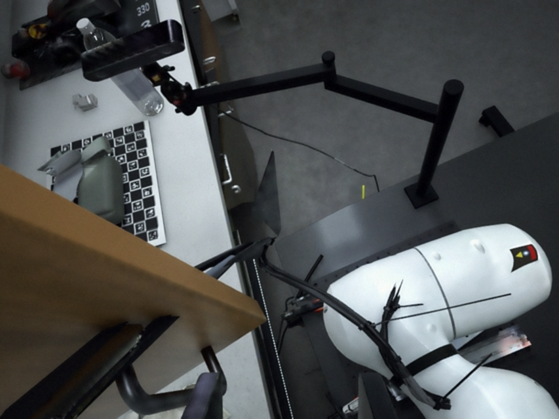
- the grey-green rounded box at (84, 170) vs the point at (208, 51) farther: The point at (208, 51).
- more remote of the point at (308, 209) and the point at (234, 383): The point at (308, 209).
- the grey-green rounded box at (84, 170) to the point at (308, 209) dist: 1071 millimetres.
- the point at (398, 143) z-depth: 1823 millimetres.
- depth at the point at (426, 345): 349 millimetres.
- camera depth of the point at (523, 177): 822 millimetres.
- the point at (426, 345) / the point at (208, 51) distance: 1693 millimetres.
- depth reading for the point at (51, 269): 106 millimetres.
